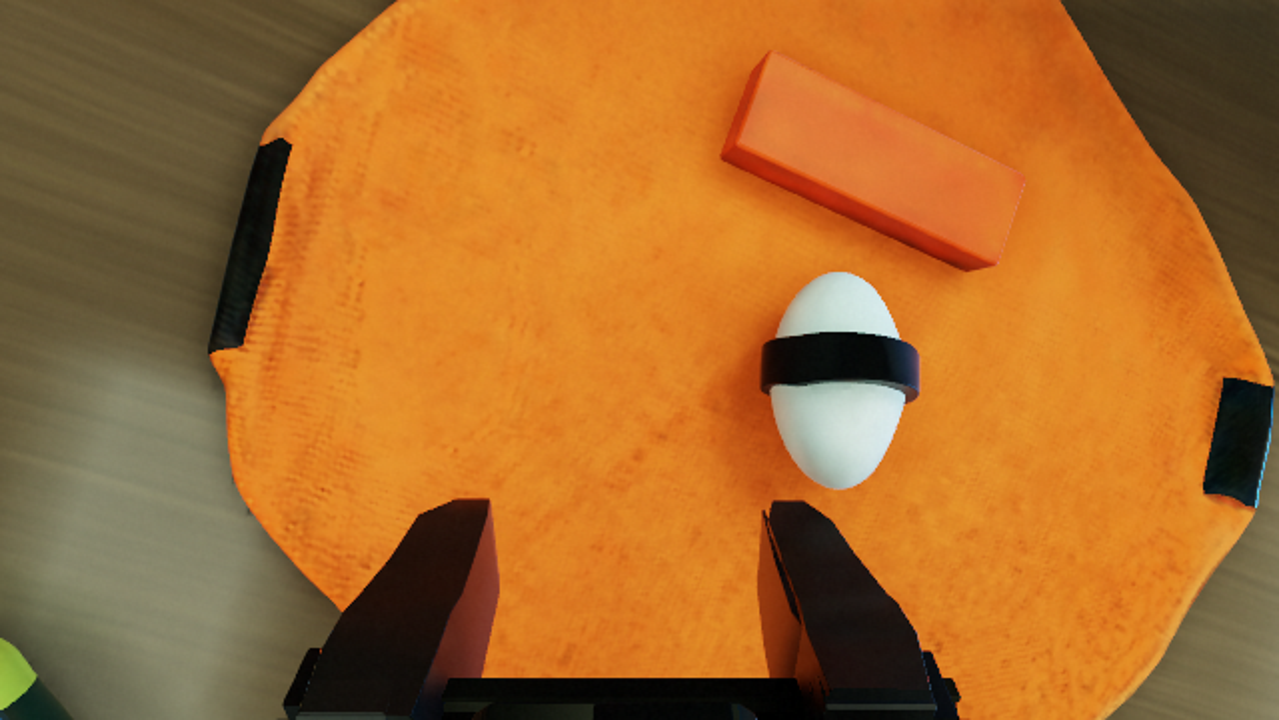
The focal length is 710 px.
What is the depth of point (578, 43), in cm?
19.8
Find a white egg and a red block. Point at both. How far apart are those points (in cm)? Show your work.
White egg: pixel (842, 333), depth ≈ 17.5 cm
Red block: pixel (824, 163), depth ≈ 19.7 cm
Offset across the image ≈ 4.8 cm
Depth offset = 19.7 - 17.5 = 2.2 cm
Straight-line distance = √(offset across the image² + depth offset²) = √(4.8² + 2.2²) = 5.3 cm
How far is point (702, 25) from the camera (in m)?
0.21
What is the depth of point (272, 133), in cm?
17.8
